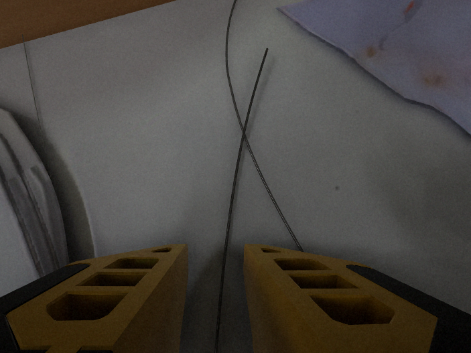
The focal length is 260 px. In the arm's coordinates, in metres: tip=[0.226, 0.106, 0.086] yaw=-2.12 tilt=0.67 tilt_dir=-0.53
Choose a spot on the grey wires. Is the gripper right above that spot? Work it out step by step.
Grey wires: at (275, 202)
Where the gripper would land: (215, 258)
Error right in the picture ≈ 0.025 m
Error up in the picture ≈ 0.022 m
Picture right, in the arm's axes = (cos(yaw), sin(yaw)) = (cos(-2.12), sin(-2.12)) = (-0.522, -0.853)
Picture up, in the arm's axes = (-sin(yaw), cos(yaw)) = (0.853, -0.522)
Move = error right * picture right + error up * picture up = 0.025 * (-0.522, -0.853) + 0.022 * (0.853, -0.522) = (0.006, -0.033) m
Target = tip + move = (0.226, 0.106) + (0.006, -0.033) = (0.232, 0.073) m
Distance to move = sqrt(0.006^2 + (-0.033)^2) = 0.034 m
Lined up (within 0.02 m)? 0.034 >= 0.02, so no
